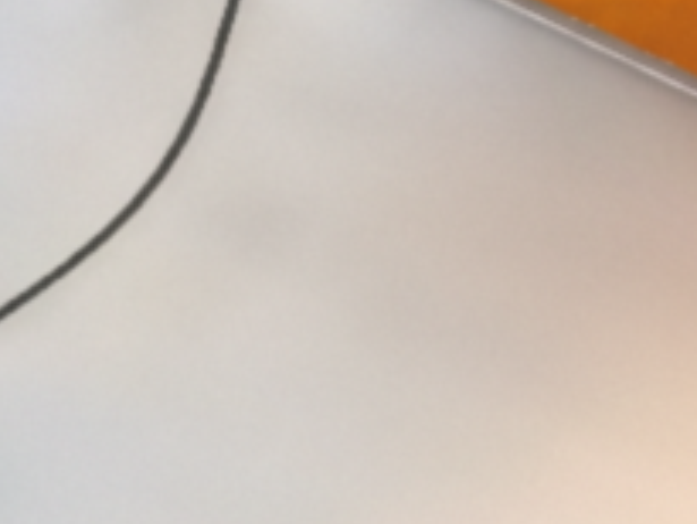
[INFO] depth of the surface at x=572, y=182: 2.44 meters
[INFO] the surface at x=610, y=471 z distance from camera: 2.35 meters
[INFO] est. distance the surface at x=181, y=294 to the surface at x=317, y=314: 0.06 meters
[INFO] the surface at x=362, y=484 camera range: 2.34 meters
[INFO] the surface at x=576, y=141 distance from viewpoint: 2.46 meters
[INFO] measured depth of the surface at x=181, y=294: 2.40 meters
